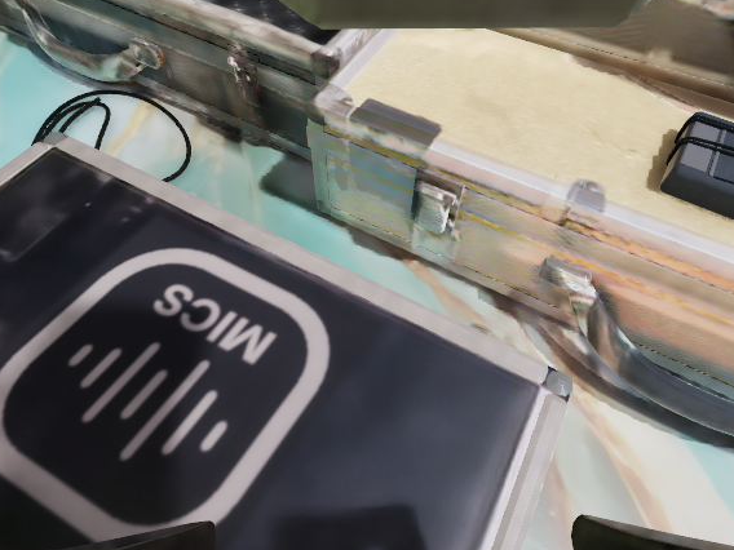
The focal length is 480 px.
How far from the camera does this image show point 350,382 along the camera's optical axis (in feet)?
0.558

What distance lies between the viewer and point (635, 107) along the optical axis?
0.841ft

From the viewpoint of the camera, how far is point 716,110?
25.6 cm

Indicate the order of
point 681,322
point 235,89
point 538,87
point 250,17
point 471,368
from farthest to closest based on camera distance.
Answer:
1. point 235,89
2. point 250,17
3. point 538,87
4. point 681,322
5. point 471,368

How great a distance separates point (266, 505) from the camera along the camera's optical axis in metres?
0.148

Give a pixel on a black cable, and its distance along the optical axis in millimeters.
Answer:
[41, 131], 371 millimeters

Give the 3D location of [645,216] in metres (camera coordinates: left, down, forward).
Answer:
(-0.125, -0.026, 0.214)

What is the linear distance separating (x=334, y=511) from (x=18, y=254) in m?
0.163

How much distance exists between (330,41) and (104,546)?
29.2cm

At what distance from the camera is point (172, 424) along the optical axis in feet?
0.530

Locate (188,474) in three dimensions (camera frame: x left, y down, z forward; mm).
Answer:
(57, 63, 153)

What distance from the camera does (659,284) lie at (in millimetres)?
228

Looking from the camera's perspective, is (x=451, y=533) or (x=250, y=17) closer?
(x=451, y=533)

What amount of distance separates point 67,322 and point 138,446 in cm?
5.9

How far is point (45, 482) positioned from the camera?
0.151 meters

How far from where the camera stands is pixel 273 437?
16.0 centimetres

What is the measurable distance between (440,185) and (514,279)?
0.255 ft

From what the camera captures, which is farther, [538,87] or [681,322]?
[538,87]
